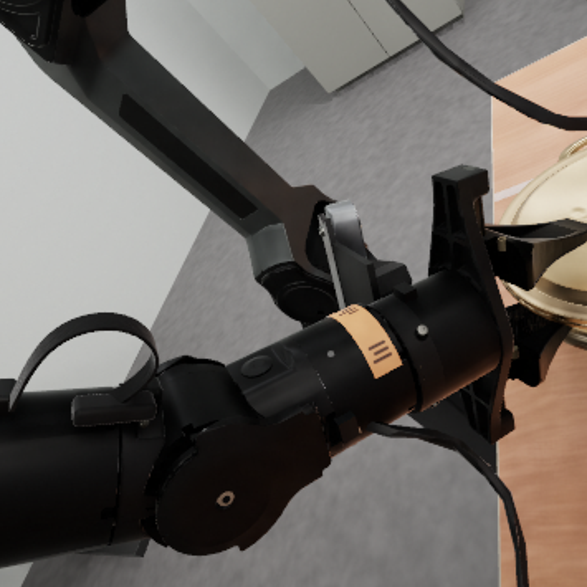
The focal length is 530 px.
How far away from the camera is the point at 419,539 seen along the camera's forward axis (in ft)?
3.889

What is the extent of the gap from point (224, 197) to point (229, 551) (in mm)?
1424

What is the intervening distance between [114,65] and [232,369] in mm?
210

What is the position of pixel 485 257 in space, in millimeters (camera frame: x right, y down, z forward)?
(91, -18, 240)

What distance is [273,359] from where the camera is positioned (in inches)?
9.30

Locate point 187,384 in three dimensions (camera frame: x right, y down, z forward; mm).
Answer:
(-42, 36, 233)

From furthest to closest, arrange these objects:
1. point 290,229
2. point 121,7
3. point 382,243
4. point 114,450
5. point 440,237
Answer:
1. point 382,243
2. point 290,229
3. point 121,7
4. point 440,237
5. point 114,450

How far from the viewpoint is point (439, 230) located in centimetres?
25.9

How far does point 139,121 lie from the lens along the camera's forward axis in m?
0.346

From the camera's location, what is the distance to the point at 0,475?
184 millimetres

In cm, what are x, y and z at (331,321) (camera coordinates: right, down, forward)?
(1.9, 1.2, 24.5)

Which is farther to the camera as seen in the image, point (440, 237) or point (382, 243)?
point (382, 243)

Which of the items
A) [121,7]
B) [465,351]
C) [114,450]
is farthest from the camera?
[121,7]

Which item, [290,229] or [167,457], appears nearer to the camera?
[167,457]

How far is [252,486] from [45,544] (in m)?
0.068

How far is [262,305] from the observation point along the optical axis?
7.296 ft

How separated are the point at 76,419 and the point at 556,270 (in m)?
0.253

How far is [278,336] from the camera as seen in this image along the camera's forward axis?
2.008 m

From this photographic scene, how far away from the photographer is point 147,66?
343 millimetres

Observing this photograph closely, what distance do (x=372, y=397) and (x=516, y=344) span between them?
0.101 m

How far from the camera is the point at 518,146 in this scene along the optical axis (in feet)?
1.723

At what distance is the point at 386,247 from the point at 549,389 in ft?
4.976

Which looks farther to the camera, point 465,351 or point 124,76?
point 124,76
